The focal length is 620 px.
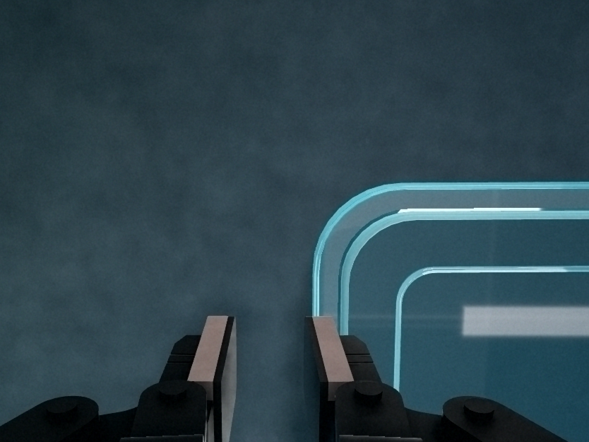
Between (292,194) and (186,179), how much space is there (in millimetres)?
31

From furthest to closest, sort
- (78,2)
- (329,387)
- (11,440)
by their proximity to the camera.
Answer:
(78,2)
(329,387)
(11,440)

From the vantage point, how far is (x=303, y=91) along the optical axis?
0.578 ft

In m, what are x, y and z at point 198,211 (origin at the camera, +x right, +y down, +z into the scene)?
(-0.028, -0.003, 0.181)

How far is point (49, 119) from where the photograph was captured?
0.573 ft

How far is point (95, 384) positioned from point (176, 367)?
0.07m

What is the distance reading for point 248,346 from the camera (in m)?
0.19

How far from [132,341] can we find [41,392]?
0.108ft

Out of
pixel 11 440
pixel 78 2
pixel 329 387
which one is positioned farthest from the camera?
pixel 78 2

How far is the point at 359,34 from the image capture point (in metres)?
0.17

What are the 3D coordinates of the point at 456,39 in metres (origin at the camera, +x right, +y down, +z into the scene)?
(0.045, -0.051, 0.175)

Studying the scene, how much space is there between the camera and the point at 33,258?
182 mm

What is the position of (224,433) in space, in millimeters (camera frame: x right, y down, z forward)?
(-14, 44, 128)

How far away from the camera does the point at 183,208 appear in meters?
0.18

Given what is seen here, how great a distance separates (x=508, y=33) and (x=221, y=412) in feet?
0.42

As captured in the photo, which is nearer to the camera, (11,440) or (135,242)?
(11,440)

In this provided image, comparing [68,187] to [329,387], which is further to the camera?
[68,187]

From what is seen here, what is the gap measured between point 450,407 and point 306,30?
4.30 inches

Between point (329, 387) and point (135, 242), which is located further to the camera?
point (135, 242)

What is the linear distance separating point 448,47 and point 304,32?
0.134 ft

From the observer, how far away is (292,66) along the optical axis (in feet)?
0.57

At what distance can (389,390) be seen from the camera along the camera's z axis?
0.12 metres

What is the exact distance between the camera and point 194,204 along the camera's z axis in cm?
18.1
